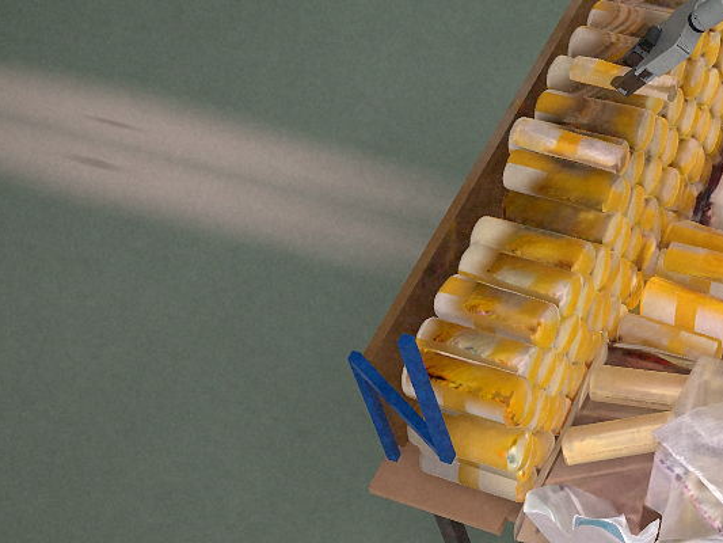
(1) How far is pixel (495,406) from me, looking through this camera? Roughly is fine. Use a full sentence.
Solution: Relative to the camera, pixel (495,406) sits at a depth of 4.3 m.
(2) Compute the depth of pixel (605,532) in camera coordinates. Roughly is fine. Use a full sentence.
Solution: Along the camera's viewing axis, pixel (605,532) is 4.5 m out.
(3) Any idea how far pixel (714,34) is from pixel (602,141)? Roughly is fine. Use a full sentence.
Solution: As the crow flies, pixel (714,34) to pixel (602,141) is 0.5 m.
